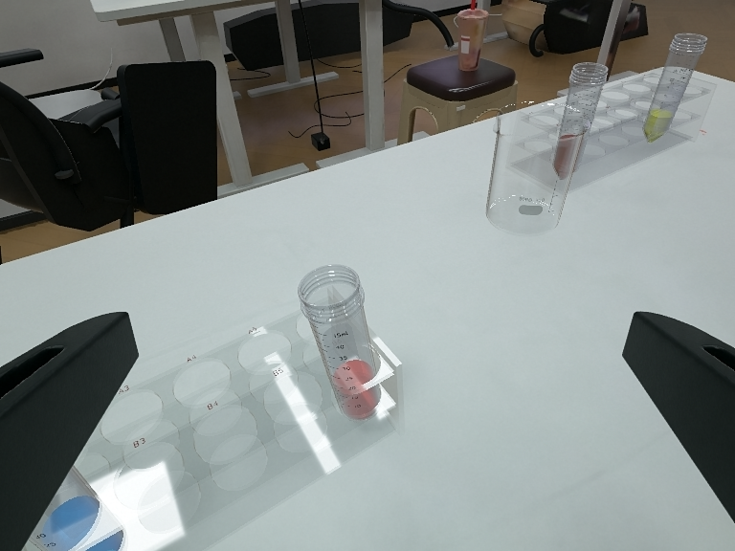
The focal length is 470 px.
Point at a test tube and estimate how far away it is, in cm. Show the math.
Location: (321, 293)
Edge pixels: (312, 331), (366, 320)
Size in pixels = √((366 - 312)² + (331 - 320)²) = 55 px
True size ≈ 2.7 cm
Depth = focal length × true size / size in pixels = 470 × 2.7 / 55 = 23.1 cm
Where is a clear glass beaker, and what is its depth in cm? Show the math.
Location: (523, 209)
Edge pixels: (506, 232), (549, 101)
Size in pixels = √((549 - 506)² + (232 - 101)²) = 138 px
True size ≈ 12.2 cm
Depth = focal length × true size / size in pixels = 470 × 12.2 / 138 = 41.6 cm
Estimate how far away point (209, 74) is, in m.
1.00
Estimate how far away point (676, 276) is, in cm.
39.1
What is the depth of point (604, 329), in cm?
35.2
